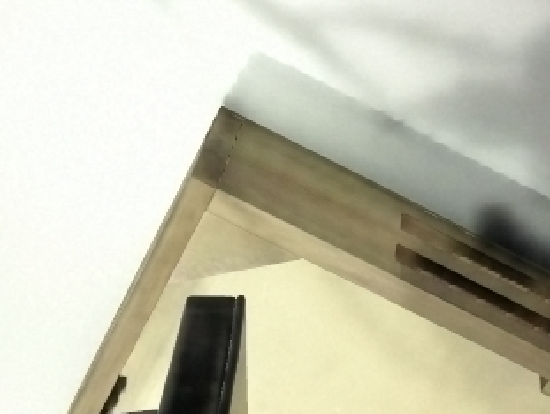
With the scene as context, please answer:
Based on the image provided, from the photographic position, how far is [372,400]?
0.470 meters

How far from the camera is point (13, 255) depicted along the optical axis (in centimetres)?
46.7

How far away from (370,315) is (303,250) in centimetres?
7.4

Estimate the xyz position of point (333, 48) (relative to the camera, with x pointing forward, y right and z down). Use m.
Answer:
(0.413, 0.018, -0.049)

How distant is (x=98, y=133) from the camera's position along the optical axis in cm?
44.0

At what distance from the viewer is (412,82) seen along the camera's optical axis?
415mm

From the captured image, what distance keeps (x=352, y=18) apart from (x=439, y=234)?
0.075 metres

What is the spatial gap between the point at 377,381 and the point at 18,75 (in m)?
0.163

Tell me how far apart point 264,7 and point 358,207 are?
0.224 feet

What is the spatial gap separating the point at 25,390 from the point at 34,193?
0.085 m

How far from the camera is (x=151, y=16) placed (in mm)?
418

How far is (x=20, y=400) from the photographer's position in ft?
1.634

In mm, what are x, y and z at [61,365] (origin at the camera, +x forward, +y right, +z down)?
(487, -79, 59)

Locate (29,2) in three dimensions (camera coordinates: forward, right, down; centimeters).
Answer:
(42.2, -7.7, -6.4)

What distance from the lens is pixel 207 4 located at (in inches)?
16.25

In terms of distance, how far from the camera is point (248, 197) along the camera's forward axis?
38.7 centimetres

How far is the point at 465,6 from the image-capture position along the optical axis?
0.401 meters
